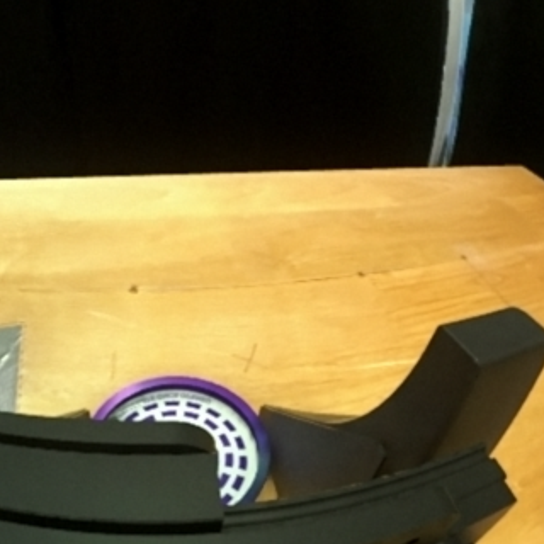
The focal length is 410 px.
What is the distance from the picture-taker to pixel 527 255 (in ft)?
0.930

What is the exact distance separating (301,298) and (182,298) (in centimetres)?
6.5

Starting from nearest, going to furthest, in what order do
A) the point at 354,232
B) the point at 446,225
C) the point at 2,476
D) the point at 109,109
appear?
the point at 2,476, the point at 354,232, the point at 446,225, the point at 109,109

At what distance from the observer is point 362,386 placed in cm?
18.3

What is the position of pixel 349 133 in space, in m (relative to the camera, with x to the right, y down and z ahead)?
(0.136, -0.223, 0.651)

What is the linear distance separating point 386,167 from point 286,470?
0.651 meters

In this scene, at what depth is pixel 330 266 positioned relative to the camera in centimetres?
25.5

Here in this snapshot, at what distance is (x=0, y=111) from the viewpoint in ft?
1.437

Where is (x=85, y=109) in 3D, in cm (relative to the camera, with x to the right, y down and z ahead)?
(-28.7, -25.0, 54.9)

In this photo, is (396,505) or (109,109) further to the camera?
(109,109)

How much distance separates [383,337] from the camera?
0.210m

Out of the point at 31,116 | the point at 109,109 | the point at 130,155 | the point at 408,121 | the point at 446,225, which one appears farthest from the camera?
the point at 408,121

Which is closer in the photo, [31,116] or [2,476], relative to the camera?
[2,476]

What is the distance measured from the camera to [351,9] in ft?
1.724

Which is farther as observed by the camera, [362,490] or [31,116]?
[31,116]

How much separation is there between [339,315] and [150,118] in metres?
0.472

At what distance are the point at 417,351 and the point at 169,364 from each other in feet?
0.404

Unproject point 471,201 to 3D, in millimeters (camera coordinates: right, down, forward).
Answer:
(189, -54, 350)

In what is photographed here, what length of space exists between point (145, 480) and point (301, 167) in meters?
0.670

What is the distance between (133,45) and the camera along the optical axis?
0.484 metres

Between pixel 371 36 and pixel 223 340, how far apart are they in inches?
21.81

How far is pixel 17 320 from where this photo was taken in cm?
18.0

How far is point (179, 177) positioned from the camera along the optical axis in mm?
331
